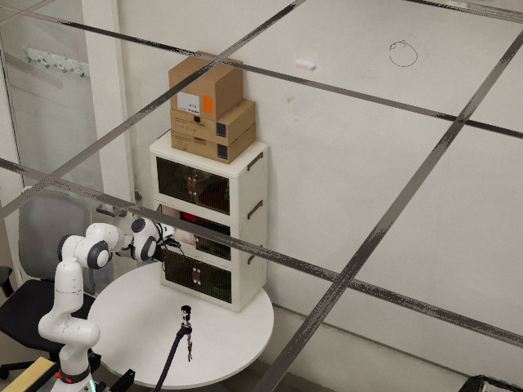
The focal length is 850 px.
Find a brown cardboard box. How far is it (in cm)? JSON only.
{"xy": [213, 150], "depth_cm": 379.1}
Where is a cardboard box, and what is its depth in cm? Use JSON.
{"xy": [203, 126], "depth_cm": 374.5}
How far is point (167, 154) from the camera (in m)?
3.88
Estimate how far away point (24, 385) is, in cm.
365.9
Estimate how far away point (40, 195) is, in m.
4.50
